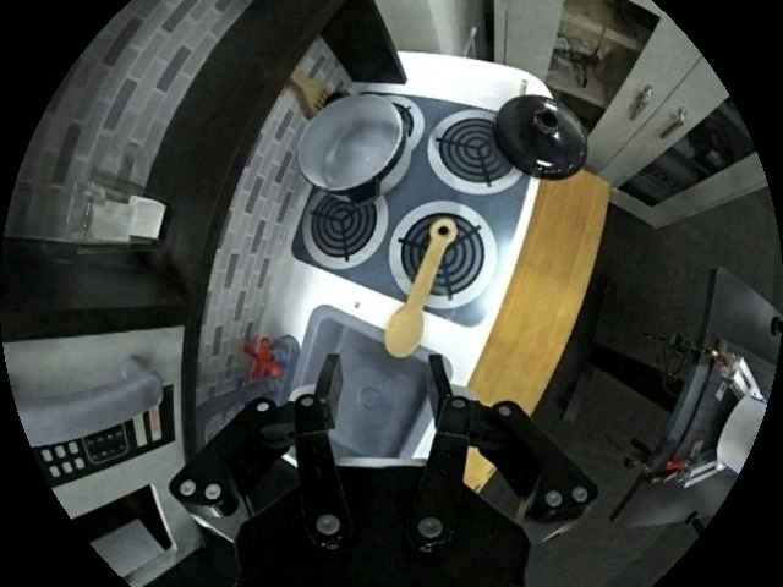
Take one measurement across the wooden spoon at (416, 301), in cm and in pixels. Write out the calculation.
True size: about 15.8 cm
Opposite edges: (393, 355), (452, 220)
Size in the image = sqrt((452 - 393)^2 + (355 - 220)^2) = 147 px
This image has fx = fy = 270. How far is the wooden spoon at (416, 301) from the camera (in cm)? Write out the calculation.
Distance from the camera = focal length * true size / size in the image = 270 * 15.8 / 147 = 29.0 cm
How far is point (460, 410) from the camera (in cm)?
9.7
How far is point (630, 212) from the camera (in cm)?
84.9
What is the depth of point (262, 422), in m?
0.088
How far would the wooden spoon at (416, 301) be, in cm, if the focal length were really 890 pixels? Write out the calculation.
Distance from the camera = focal length * true size / size in the image = 890 * 15.8 / 147 = 95.7 cm
